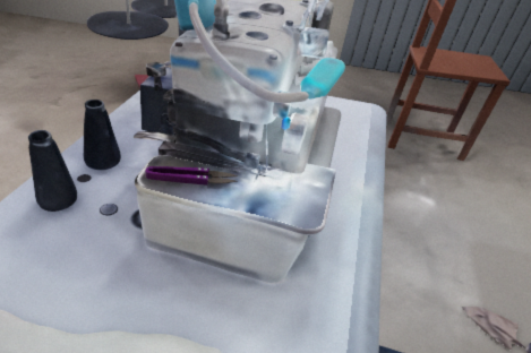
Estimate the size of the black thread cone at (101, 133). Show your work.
Actual size ≈ 10.9 cm
Endpoints: (101, 100), (101, 169)
Apparent size = 169 − 100 = 69 px
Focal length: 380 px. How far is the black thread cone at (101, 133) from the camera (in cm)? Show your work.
Depth = focal length × actual size / apparent size = 380 × 10.9 / 69 = 60.0 cm
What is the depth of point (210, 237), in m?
0.434
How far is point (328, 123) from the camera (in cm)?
58.1
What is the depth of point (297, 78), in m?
0.459
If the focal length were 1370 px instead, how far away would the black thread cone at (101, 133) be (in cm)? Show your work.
Depth = focal length × actual size / apparent size = 1370 × 10.9 / 69 = 216.4 cm
